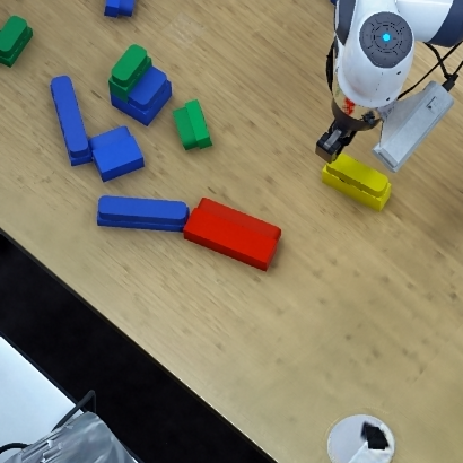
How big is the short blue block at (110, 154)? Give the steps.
Real size ~ 6.6 cm
Opposite edges: (93, 161), (137, 144)
Size in pixels = sqrt((137 - 93)**2 + (161 - 144)**2) = 47 px
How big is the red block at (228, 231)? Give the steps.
Real size ~ 13.2 cm
Opposite edges: (189, 216), (276, 251)
Size in pixels = sqrt((276 - 189)**2 + (251 - 216)**2) = 94 px
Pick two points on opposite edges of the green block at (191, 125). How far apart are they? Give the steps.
Real size ~ 6.2 cm
Opposite edges: (185, 106), (198, 146)
Size in pixels = sqrt((198 - 185)**2 + (146 - 106)**2) = 42 px
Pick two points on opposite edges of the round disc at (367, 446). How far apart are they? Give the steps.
Real size ~ 8.9 cm
Opposite edges: (328, 446), (394, 446)
Size in pixels = 394 - 328 = 66 px
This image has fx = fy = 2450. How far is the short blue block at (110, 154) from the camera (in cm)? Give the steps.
Depth = focal length * real size / size in pixels = 2450 * 6.6 / 47 = 344.0 cm
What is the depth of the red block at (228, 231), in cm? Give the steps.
Depth = focal length * real size / size in pixels = 2450 * 13.2 / 94 = 344.0 cm
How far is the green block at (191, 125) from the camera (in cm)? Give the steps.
Depth = focal length * real size / size in pixels = 2450 * 6.2 / 42 = 361.7 cm
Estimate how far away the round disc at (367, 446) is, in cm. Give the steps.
Depth = focal length * real size / size in pixels = 2450 * 8.9 / 66 = 330.4 cm
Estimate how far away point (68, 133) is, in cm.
346.8
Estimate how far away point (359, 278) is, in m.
3.452
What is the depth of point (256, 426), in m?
3.358
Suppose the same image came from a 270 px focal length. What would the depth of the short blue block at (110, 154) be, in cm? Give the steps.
Depth = focal length * real size / size in pixels = 270 * 6.6 / 47 = 37.9 cm
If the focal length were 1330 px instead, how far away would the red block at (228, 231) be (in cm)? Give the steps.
Depth = focal length * real size / size in pixels = 1330 * 13.2 / 94 = 186.8 cm
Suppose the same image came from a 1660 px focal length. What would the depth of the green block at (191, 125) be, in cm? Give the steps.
Depth = focal length * real size / size in pixels = 1660 * 6.2 / 42 = 245.0 cm
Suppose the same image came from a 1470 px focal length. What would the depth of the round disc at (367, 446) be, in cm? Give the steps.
Depth = focal length * real size / size in pixels = 1470 * 8.9 / 66 = 198.2 cm
